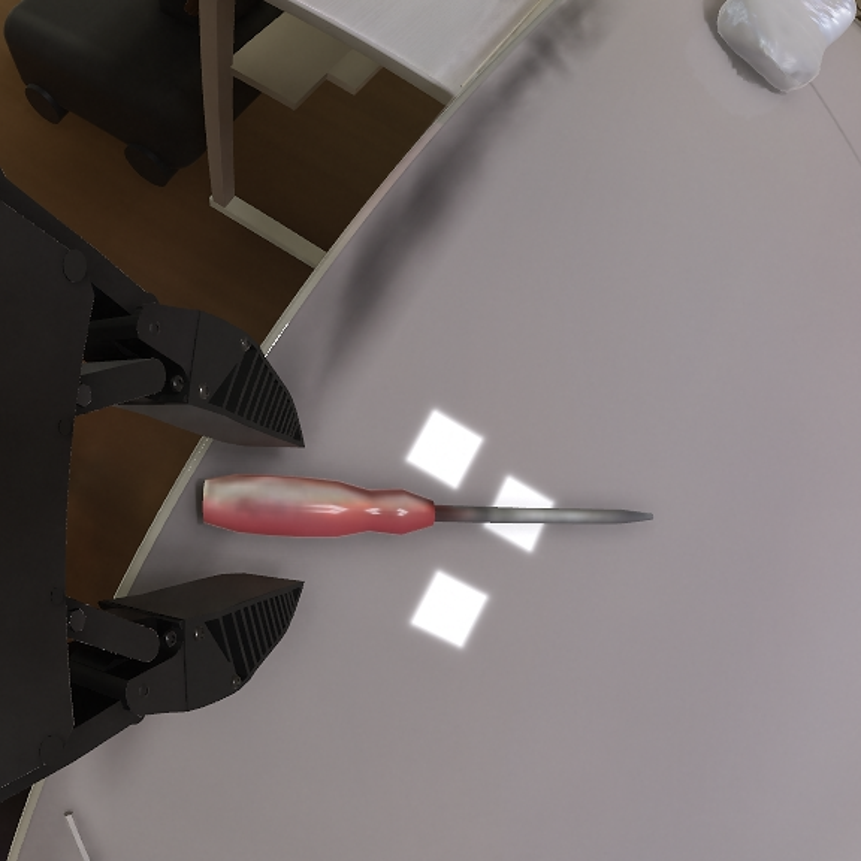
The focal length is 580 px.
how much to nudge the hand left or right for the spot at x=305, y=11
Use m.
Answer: Left 0.07 metres.
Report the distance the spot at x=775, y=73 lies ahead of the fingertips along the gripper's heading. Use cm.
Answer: 13 centimetres.
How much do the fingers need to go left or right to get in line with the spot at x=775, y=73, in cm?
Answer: Right 24 centimetres.
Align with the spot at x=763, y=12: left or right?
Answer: Right.
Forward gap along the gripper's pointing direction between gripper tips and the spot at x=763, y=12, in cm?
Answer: 10 centimetres.
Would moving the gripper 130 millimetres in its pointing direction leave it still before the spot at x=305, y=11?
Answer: No.
